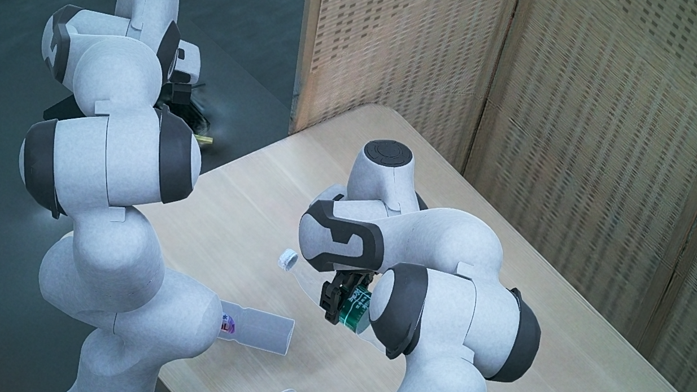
> Any idea how far the blue-grey bottle at (257, 336) is from point (671, 194)?
Options: 2 feet | 3 feet
3 feet
> Where along the depth axis is the blue-grey bottle at (257, 336), counting from the camera?
Options: 3 feet | 2 feet | 11 feet | 6 feet
11 feet
> How far away does point (448, 17) sit from the point where this was shot?
Options: 25 feet | 13 feet | 49 feet | 7 feet
13 feet
> Estimate depth: point (268, 308).
Options: 12 feet | 5 feet
12 feet
> Estimate the distance between the camera and point (131, 154).
Options: 4 feet | 2 feet | 9 feet
9 feet
